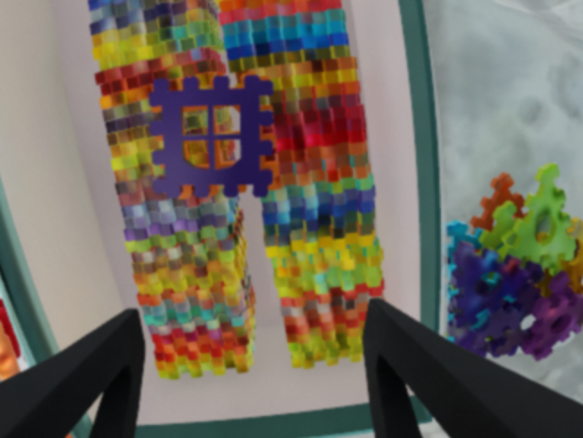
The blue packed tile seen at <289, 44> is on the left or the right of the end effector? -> right
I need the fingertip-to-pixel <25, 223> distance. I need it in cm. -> 11.1
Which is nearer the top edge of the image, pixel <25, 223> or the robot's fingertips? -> pixel <25, 223>
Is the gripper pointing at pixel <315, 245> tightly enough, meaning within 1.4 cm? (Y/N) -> N
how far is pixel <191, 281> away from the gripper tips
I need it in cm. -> 9.4
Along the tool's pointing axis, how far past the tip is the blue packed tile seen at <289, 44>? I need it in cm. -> 9.5
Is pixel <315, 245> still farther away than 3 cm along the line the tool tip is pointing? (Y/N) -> Y
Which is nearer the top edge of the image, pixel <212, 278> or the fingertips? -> pixel <212, 278>
